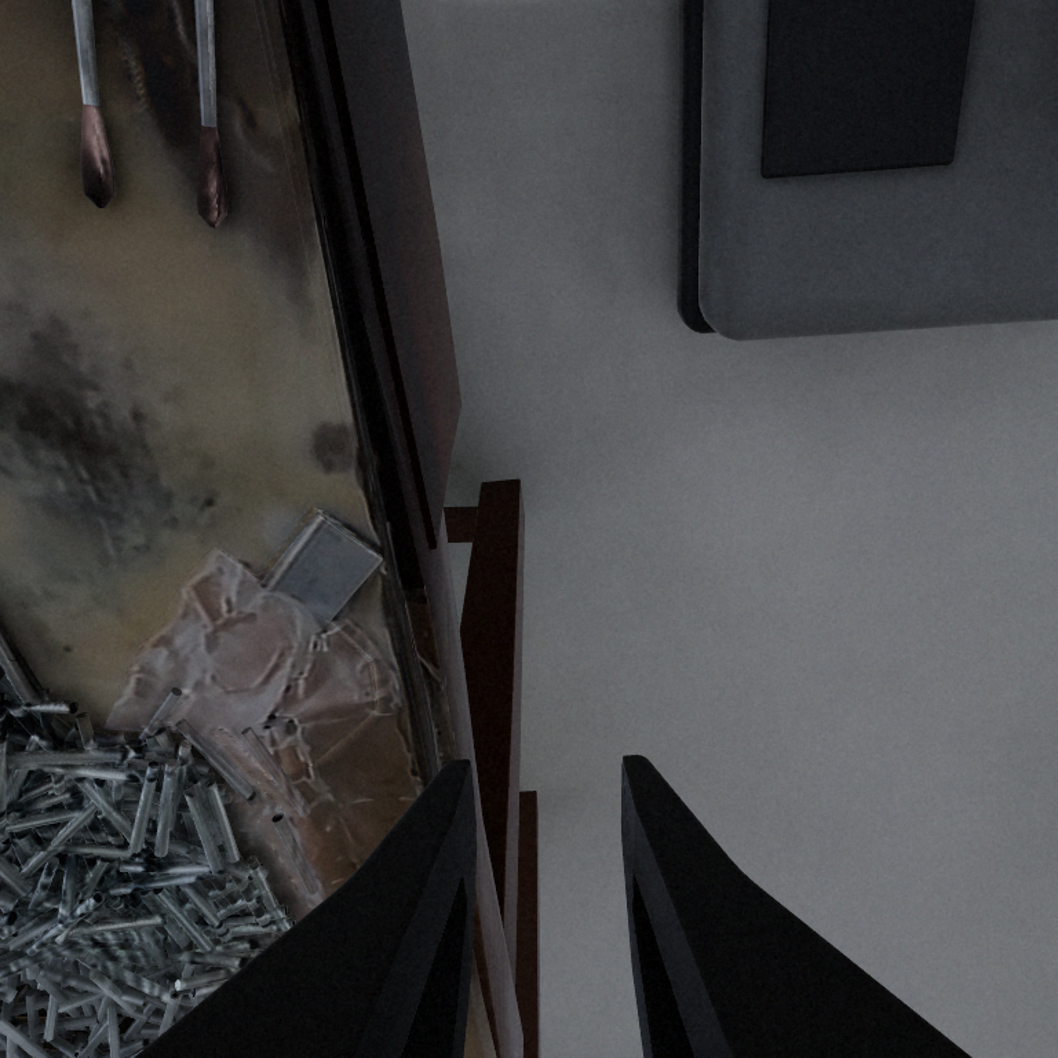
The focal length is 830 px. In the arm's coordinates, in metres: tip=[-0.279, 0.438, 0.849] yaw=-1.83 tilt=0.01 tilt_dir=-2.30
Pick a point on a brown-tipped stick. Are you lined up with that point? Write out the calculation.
Brown-tipped stick: at (210, 203)
Going straight down, the gripper lands at: (534, 219)
Offset right in the picture ~ -0.069 m
Offset up in the picture ~ 0.071 m
Picture right, in the arm's axes = (cos(yaw), sin(yaw)) = (cos(-1.83), sin(-1.83)) = (-0.256, -0.967)
Picture up, in the arm's axes = (-sin(yaw), cos(yaw)) = (0.967, -0.256)
Move = offset right * picture right + offset up * picture up = -0.069 * (-0.256, -0.967) + 0.071 * (0.967, -0.256) = (0.086, 0.049) m
Target = tip + move = (-0.279, 0.438) + (0.086, 0.049) = (-0.193, 0.487) m
Distance to move = sqrt(0.086**2 + 0.049**2) = 0.099 m
Lined up (within 0.02 m)? 0.099 >= 0.02, so no
